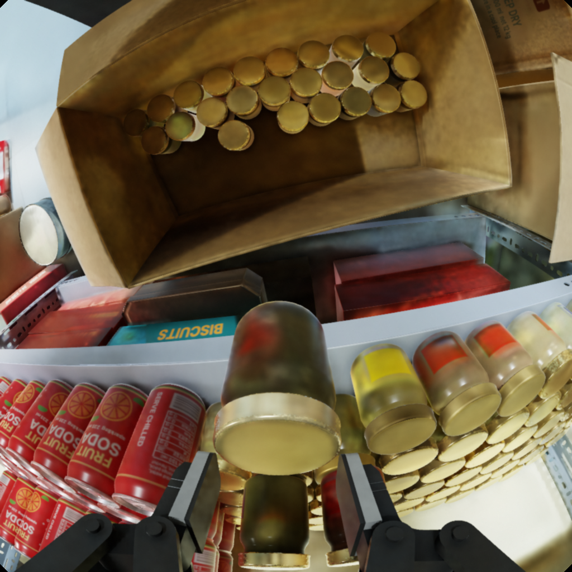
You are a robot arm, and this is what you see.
the depth at the spot at (x=439, y=84)? Tell me briefly.
Maybe 11.6 in.
Checking: how far is the spot at (x=428, y=491) from my camera right now? Tell me briefly.
8.9 in or so.
how about the spot at (x=386, y=186), is it farther than 30 in from the camera
nope
Which is farther away in this picture, the spot at (x=396, y=9) or the spot at (x=179, y=211)? Tell me briefly.
The spot at (x=179, y=211) is the farther one.
In terms of distance from the camera, does the spot at (x=39, y=362) exceed the spot at (x=401, y=37)?
nope
